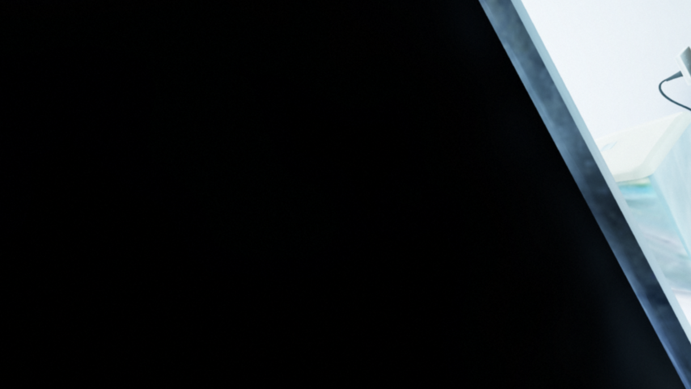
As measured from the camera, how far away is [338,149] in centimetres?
29.4

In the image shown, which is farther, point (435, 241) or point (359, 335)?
point (435, 241)

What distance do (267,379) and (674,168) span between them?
1.035 m

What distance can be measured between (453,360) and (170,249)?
0.379 m

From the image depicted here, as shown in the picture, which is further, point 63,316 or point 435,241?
point 435,241

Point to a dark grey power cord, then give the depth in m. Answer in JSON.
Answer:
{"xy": [668, 98], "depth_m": 0.615}

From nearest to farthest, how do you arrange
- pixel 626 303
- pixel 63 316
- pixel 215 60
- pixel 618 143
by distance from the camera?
1. pixel 63 316
2. pixel 215 60
3. pixel 626 303
4. pixel 618 143

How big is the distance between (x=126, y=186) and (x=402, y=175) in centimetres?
31.2

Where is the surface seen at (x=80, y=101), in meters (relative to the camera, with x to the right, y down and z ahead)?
(-0.252, -0.089, 0.219)

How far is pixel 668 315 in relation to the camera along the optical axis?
0.434 metres

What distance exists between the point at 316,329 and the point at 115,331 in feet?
0.596

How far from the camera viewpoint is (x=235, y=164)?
0.253 meters

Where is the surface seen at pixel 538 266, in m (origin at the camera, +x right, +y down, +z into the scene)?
(0.346, 0.129, 0.380)

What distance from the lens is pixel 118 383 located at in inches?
7.76

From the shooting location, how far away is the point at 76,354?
0.192 metres

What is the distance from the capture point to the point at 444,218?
0.332m

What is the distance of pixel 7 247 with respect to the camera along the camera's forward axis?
0.190m

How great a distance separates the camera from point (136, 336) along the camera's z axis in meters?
0.205
